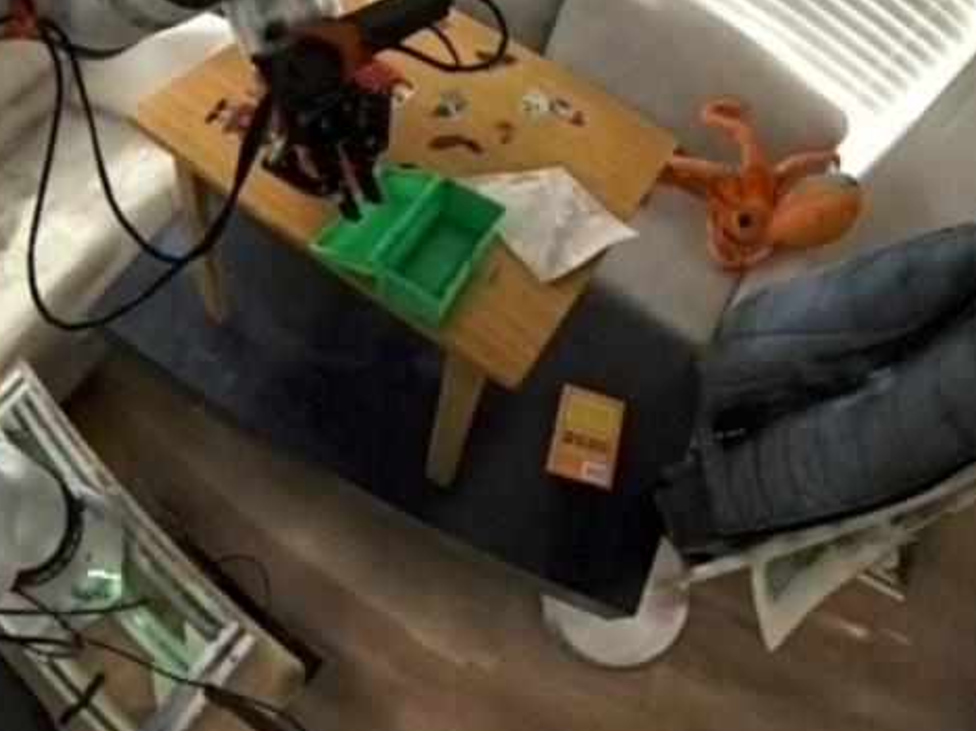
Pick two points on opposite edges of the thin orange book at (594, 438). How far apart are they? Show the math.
Actual size ≈ 13.0 cm
Opposite edges: (556, 430), (618, 443)
Size in the image = √((618 − 556)² + (443 − 430)²) = 63 px
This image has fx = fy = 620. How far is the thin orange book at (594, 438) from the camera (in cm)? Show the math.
Depth = focal length × actual size / size in the image = 620 × 13.0 / 63 = 127.9 cm
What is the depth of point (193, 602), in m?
0.582
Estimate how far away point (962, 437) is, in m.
0.578
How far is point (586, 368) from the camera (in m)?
1.287
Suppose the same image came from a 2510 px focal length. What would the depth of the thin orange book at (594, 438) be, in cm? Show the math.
Depth = focal length × actual size / size in the image = 2510 × 13.0 / 63 = 517.9 cm
